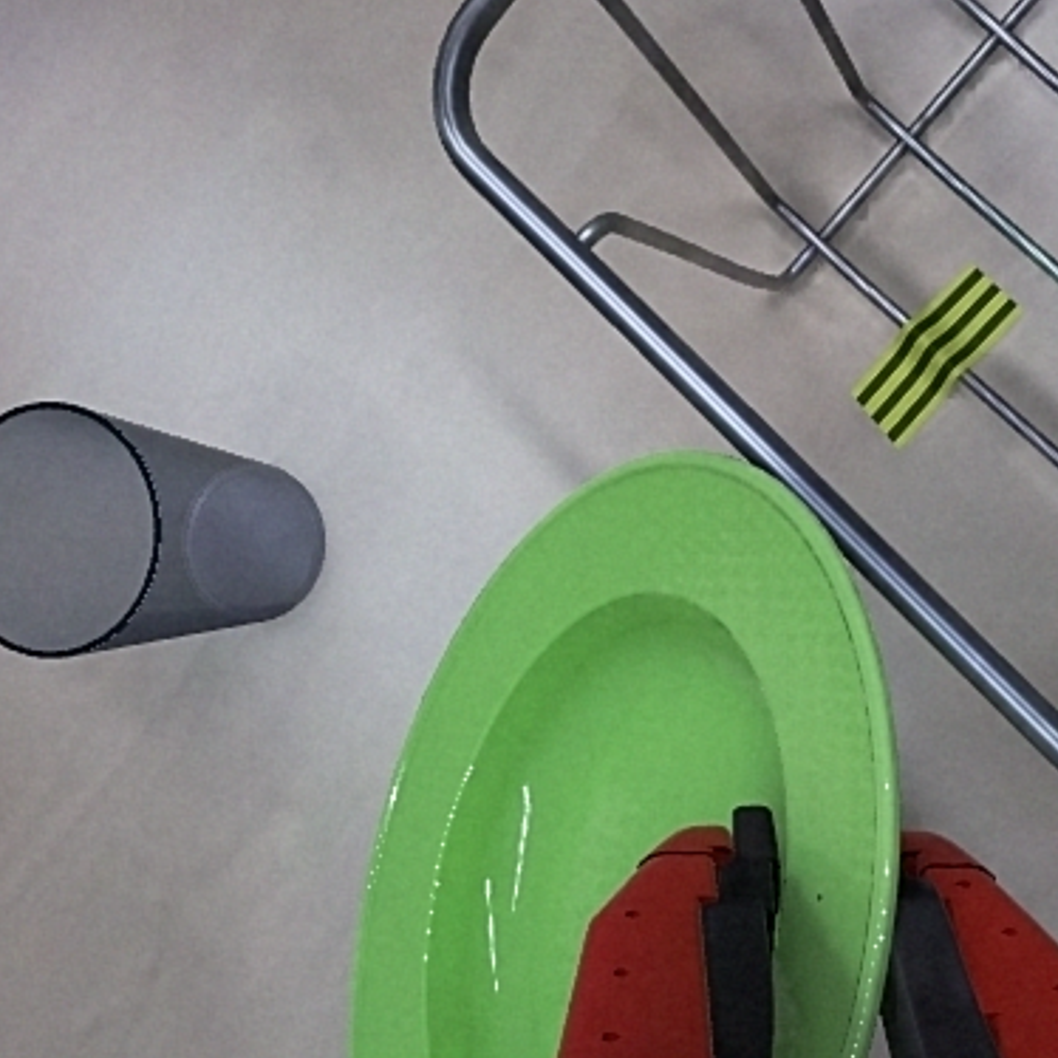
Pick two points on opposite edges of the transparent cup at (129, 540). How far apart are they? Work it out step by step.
True size ≈ 4.2 cm
Edges: (95, 652), (162, 433)
Size in the image = √((162 − 95)² + (652 − 433)²) = 229 px
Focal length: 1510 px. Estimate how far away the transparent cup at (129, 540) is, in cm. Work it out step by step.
Distance = focal length × true size ÷ size in the image = 1510 × 4.2 ÷ 229 = 27.7 cm
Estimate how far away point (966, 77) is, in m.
0.29
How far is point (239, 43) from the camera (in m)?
0.33
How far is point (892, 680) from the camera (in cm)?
30.0
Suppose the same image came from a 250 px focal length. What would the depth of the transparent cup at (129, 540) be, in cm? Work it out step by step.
Distance = focal length × true size ÷ size in the image = 250 × 4.2 ÷ 229 = 4.6 cm
